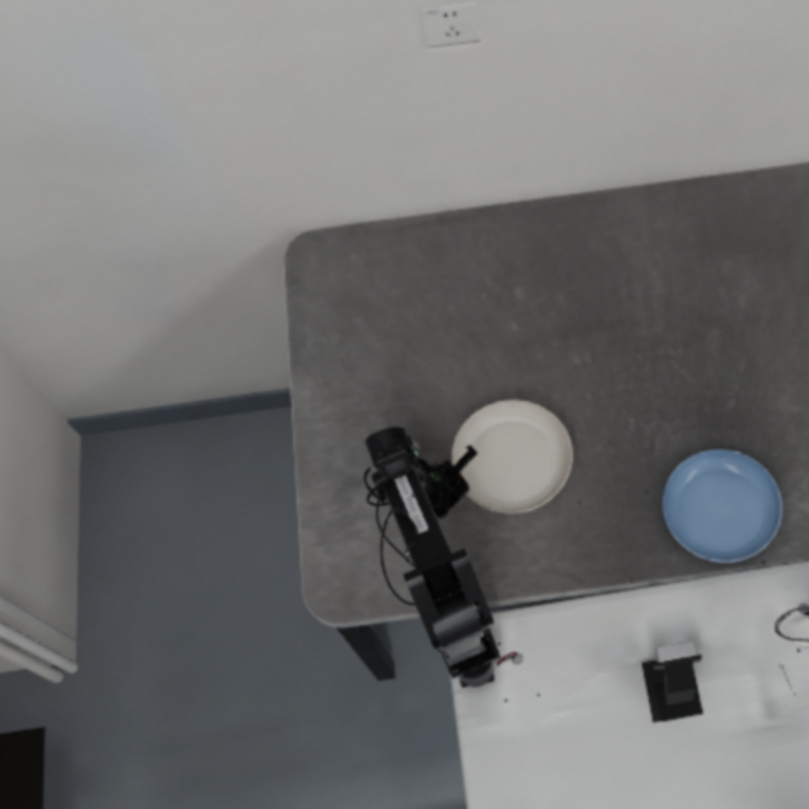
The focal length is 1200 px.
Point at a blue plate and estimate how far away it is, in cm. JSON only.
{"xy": [703, 494], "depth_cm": 203.1}
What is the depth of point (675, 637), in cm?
193.1
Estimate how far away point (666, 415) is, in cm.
209.4
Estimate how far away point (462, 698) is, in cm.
189.4
